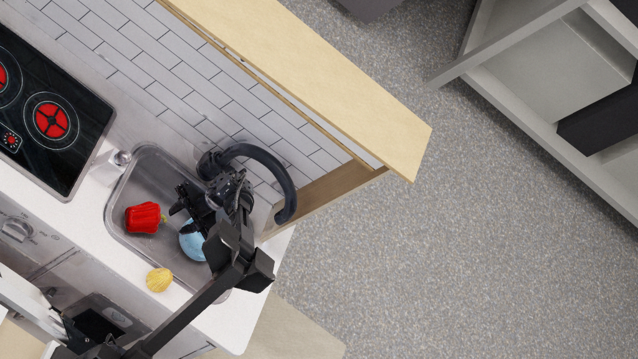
**I'm trying to figure out if the oven knob at (20, 227) or the spot at pixel (490, 58) is closer to the camera. Which?**
The oven knob at (20, 227)

**Is the red bell pepper at (139, 220) less than 1.7 m out from the lens? True or false?**
False

**Checking: how far is the spot at pixel (368, 193) from my camera right now?**
3.51 m

**Which one's nearer, the spot at pixel (44, 48) or the spot at pixel (361, 220)?**
The spot at pixel (44, 48)

**For this image, is the camera closer to the spot at pixel (627, 349) or not, when compared with the yellow corn at (164, 277)? True or false?**
False

**Estimate how far from the lens the shaker at (110, 162) is.**
2.31 m

